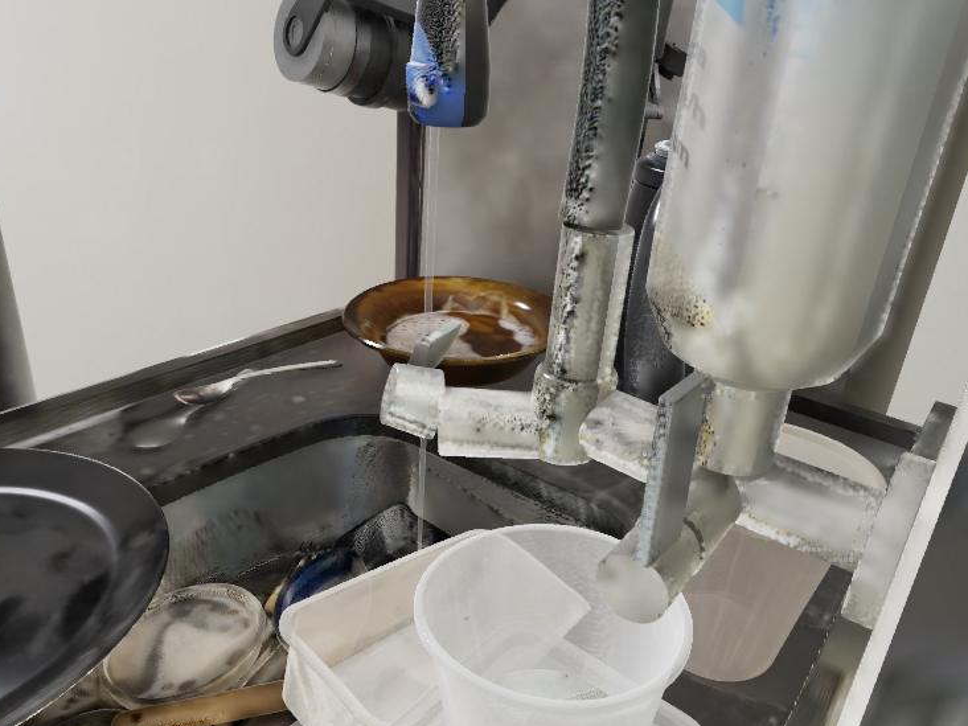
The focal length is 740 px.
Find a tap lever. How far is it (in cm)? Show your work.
Location: (663, 525)
Edge pixels: (653, 563), (685, 378)
Apparent size = √((685 − 653)² + (563 − 378)²) = 188 px
Physical size ≈ 4.4 cm
Distance = focal length × physical size / apparent size = 740 × 4.4 / 188 = 17.3 cm
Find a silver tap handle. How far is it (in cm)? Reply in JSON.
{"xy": [403, 403], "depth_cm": 24.2}
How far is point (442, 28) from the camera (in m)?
0.364
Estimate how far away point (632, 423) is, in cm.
22.9
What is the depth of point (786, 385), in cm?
17.9
